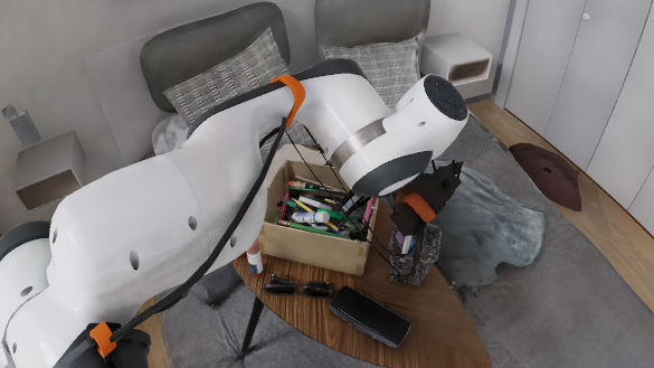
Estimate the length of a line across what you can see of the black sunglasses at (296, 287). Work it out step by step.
True span ~ 14.0 cm
Edges: (269, 283), (336, 293)
Apparent span = sqrt((336 - 269)**2 + (293 - 283)**2) = 68 px
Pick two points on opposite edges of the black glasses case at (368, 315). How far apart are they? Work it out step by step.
True span ~ 15.8 cm
Edges: (334, 296), (405, 337)
Apparent span = sqrt((405 - 334)**2 + (337 - 296)**2) = 82 px
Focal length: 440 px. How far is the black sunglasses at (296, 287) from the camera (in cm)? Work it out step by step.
Depth = focal length * true span / apparent span = 440 * 14.0 / 68 = 90.6 cm
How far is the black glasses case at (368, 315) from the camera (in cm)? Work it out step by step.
Depth = focal length * true span / apparent span = 440 * 15.8 / 82 = 84.8 cm
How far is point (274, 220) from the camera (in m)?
0.953
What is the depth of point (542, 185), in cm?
226.4
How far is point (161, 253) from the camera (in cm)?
30.3
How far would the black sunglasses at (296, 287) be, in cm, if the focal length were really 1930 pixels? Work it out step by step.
Depth = focal length * true span / apparent span = 1930 * 14.0 / 68 = 397.4 cm
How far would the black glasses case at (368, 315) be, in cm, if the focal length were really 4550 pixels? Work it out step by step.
Depth = focal length * true span / apparent span = 4550 * 15.8 / 82 = 876.7 cm
